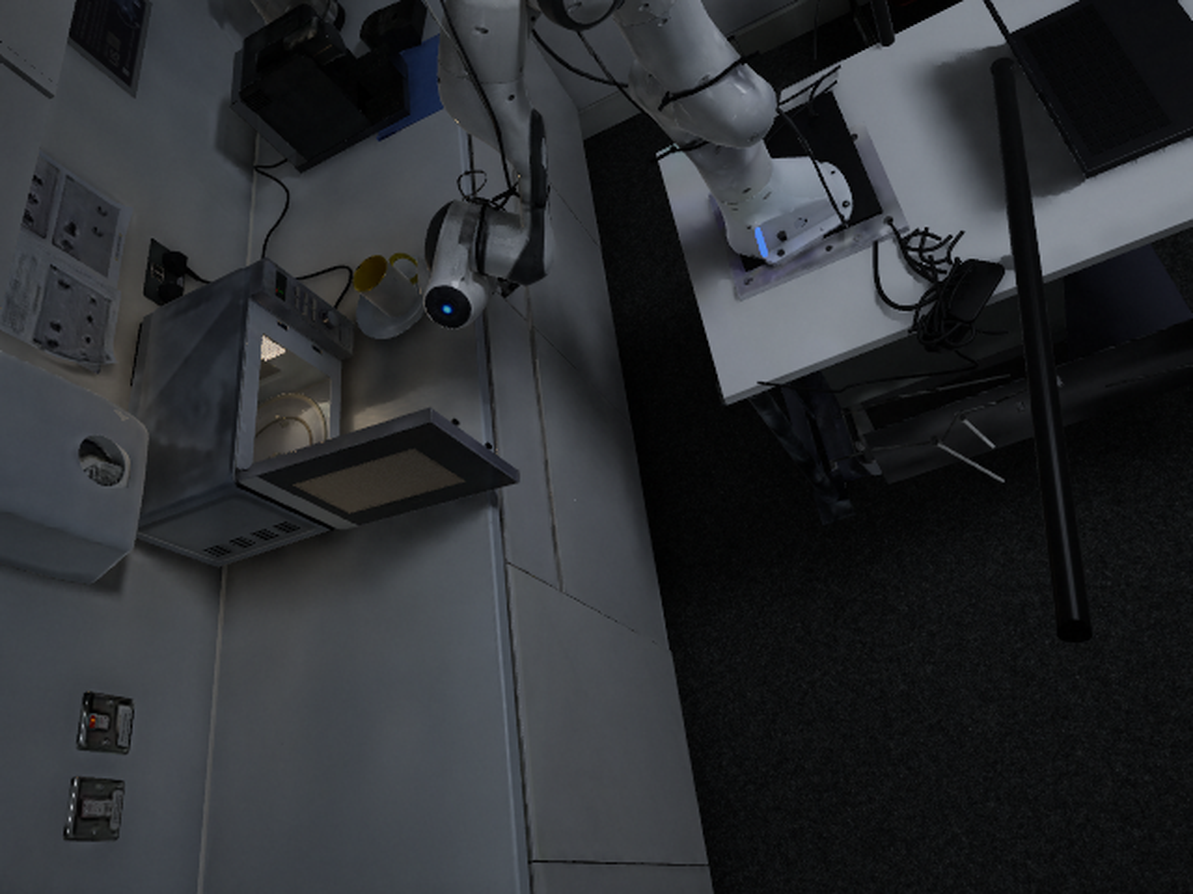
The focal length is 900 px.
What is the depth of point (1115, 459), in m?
1.92
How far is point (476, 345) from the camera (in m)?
1.62
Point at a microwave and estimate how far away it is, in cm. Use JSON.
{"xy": [202, 483], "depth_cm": 141.0}
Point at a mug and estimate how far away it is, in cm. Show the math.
Pixel: (371, 272)
Edges: (384, 259), (384, 312)
Size in pixels = 312 - 259 = 53 px
Real size: about 10.0 cm
Distance from the camera = focal length * real size / size in pixels = 900 * 10.0 / 53 = 169.8 cm
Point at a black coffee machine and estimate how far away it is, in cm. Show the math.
Pixel: (278, 77)
Edges: (244, 120), (389, 41)
Size in pixels = sqrt((389 - 244)^2 + (120 - 41)^2) = 165 px
Real size: about 36.6 cm
Distance from the camera = focal length * real size / size in pixels = 900 * 36.6 / 165 = 199.6 cm
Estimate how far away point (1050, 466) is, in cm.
75.2
